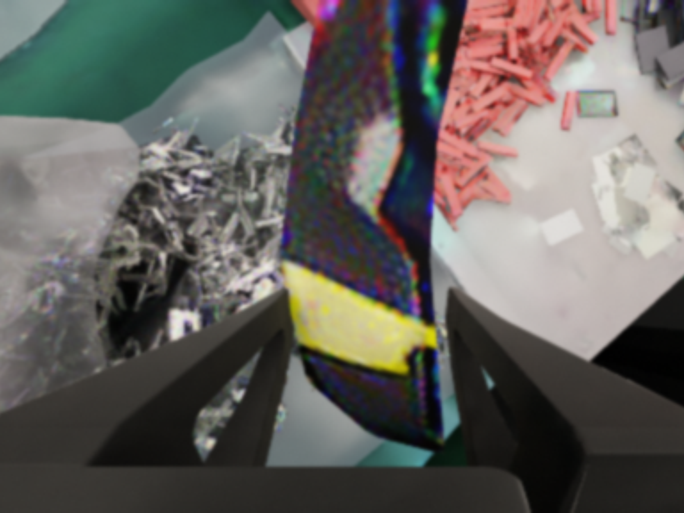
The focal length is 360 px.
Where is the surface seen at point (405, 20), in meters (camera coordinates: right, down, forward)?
(0.016, -0.058, 0.087)

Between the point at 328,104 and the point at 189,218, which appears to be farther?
the point at 189,218

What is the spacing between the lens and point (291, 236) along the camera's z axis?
113mm

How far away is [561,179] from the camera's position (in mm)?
237

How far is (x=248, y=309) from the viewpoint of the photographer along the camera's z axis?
0.098 m

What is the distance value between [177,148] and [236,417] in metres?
0.215

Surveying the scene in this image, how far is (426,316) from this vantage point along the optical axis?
10.7 cm

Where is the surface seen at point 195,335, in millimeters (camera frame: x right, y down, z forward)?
(-30, 17, 80)

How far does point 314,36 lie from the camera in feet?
0.309

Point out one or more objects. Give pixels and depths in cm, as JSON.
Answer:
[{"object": "white shallow tray", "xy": [576, 303], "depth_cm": 22.6}, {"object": "off-white thin chips", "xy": [672, 223], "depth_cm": 22.5}]

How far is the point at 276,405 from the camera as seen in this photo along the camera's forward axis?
0.108 metres

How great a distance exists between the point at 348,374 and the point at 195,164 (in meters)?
0.197

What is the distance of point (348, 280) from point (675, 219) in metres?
0.265

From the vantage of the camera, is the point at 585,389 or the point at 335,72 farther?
the point at 335,72

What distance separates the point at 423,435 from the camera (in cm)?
11.8

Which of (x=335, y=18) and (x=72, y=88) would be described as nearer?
(x=335, y=18)

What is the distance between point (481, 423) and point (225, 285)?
7.25 inches

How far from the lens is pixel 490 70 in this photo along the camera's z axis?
0.777 feet
